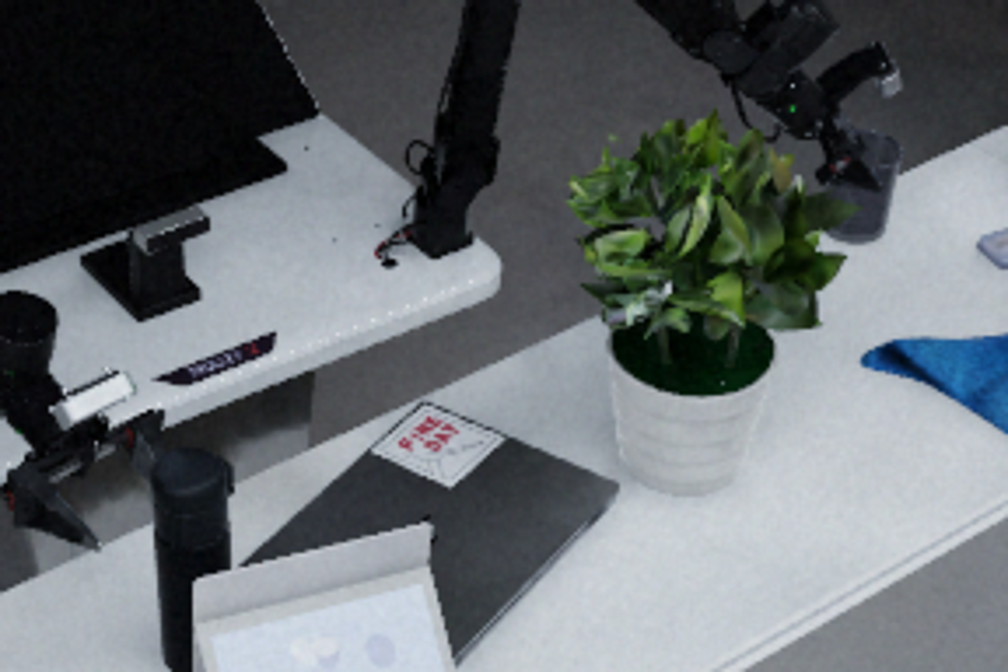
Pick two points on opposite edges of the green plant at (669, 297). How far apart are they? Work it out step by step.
Actual size ~ 28.0 cm
Endpoints: (612, 403), (760, 133)
Apparent size = sqrt((760 - 612)**2 + (403 - 133)**2) = 308 px
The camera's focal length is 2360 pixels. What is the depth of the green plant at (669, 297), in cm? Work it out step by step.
Distance from the camera = focal length * actual size / apparent size = 2360 * 28.0 / 308 = 214.5 cm
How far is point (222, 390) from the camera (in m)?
2.364
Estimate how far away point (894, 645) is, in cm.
168.4
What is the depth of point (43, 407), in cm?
203.7
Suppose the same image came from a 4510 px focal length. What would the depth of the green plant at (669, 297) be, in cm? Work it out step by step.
Distance from the camera = focal length * actual size / apparent size = 4510 * 28.0 / 308 = 410.0 cm
